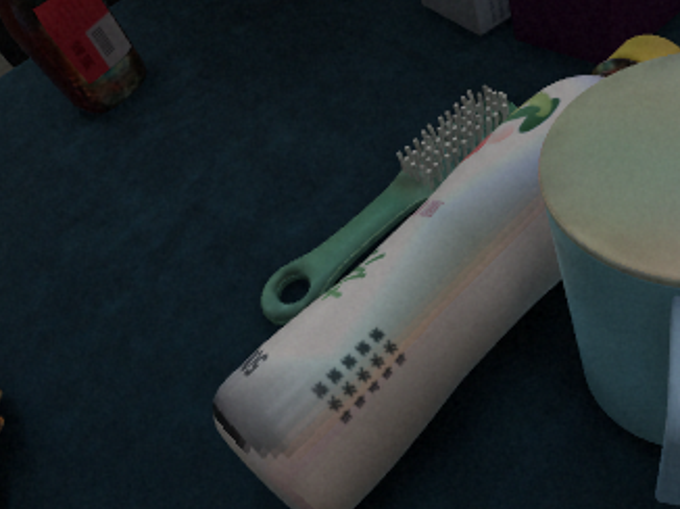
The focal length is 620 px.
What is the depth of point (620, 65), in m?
0.250
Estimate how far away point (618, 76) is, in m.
0.165
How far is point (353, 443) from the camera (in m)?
0.185
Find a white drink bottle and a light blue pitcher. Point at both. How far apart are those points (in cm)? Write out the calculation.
White drink bottle: at (476, 240), depth ≈ 20.6 cm
Light blue pitcher: at (645, 328), depth ≈ 14.6 cm
Gap in the image plane ≈ 4.1 cm
Depth gap = 20.6 − 14.6 = 6.0 cm
Straight-line distance = √(gap in the image plane² + depth gap²) = √(4.1² + 6.0²) = 7.3 cm
